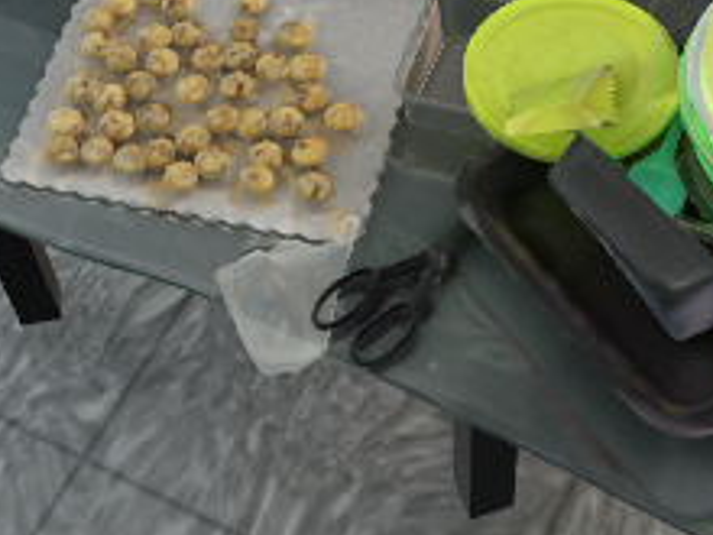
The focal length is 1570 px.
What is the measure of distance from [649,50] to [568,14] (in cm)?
8.0

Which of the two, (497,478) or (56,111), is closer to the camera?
(56,111)

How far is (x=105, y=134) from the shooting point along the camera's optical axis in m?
1.427

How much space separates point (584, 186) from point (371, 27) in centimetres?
31.6

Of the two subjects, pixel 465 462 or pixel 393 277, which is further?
pixel 465 462

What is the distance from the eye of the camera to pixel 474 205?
4.389ft

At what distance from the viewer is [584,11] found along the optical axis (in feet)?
4.702

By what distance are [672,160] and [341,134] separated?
0.953 ft

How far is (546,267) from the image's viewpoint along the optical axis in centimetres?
134.5

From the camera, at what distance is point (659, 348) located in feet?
4.268

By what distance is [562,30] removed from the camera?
142.0cm

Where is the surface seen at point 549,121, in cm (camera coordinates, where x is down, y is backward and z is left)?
(-12.1, -131.1, -15.9)

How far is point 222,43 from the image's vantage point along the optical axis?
1.493m

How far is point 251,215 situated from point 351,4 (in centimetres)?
25.5

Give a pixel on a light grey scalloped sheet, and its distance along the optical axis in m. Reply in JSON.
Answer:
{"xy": [348, 30], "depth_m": 1.492}

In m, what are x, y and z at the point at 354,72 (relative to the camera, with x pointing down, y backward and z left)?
(-0.181, -1.465, 0.001)

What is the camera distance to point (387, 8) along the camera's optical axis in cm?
150.4
